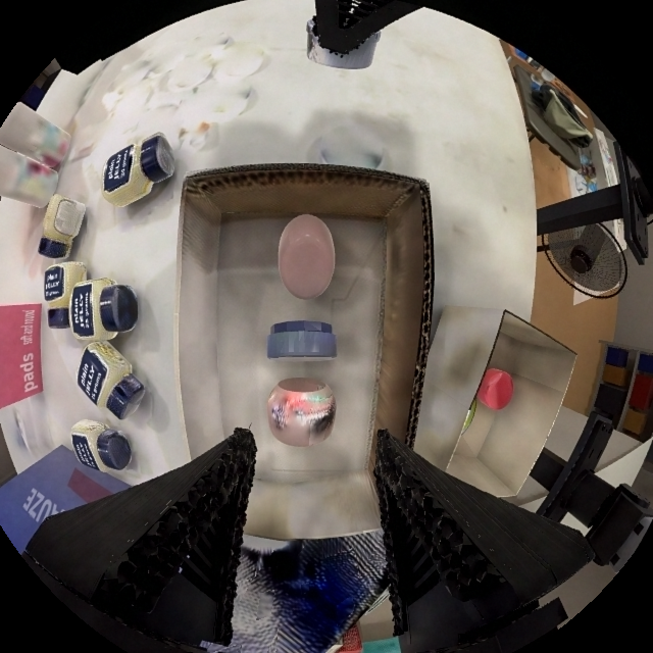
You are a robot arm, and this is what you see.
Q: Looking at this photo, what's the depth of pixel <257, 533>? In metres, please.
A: 0.116 m
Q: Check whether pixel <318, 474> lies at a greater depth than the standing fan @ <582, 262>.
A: no
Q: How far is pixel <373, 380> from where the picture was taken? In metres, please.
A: 0.167 m
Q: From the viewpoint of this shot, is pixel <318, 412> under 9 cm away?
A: no
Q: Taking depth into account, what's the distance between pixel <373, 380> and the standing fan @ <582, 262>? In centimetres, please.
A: 107.4 cm
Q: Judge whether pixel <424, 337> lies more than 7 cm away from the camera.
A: yes
